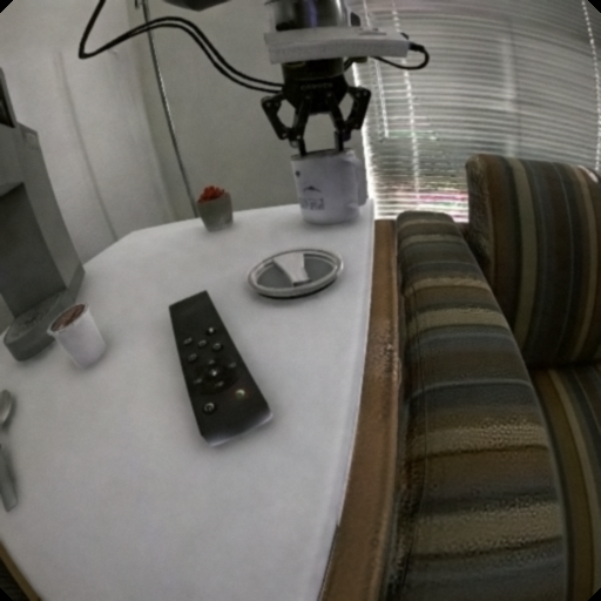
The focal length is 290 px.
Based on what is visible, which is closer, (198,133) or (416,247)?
(416,247)

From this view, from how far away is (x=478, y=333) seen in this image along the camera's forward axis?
0.24 m

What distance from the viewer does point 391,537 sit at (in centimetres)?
13.8

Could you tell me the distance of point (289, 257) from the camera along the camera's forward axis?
0.29 metres

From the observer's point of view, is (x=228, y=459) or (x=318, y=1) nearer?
(x=228, y=459)

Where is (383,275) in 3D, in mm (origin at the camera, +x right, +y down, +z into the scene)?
(95, -29, 319)

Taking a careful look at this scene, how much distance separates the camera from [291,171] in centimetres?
85.3

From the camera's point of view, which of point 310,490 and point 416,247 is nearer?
point 310,490

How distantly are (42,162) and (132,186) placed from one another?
567 millimetres

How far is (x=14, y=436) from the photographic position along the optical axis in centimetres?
13.8

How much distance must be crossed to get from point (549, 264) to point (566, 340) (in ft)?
0.47

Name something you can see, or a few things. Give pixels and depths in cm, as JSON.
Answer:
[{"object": "white mug", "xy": [339, 181], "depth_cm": 34.7}, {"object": "red-topped cup", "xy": [217, 204], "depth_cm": 43.3}, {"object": "black remote control", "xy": [238, 406], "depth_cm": 14.0}]

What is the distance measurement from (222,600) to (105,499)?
8.8 centimetres

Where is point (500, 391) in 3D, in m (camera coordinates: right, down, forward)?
(0.160, 0.073, 0.182)

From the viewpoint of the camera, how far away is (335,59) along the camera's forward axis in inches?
9.24

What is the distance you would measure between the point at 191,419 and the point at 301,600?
0.384 ft

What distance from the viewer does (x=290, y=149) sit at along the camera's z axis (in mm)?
810

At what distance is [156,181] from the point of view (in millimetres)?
938
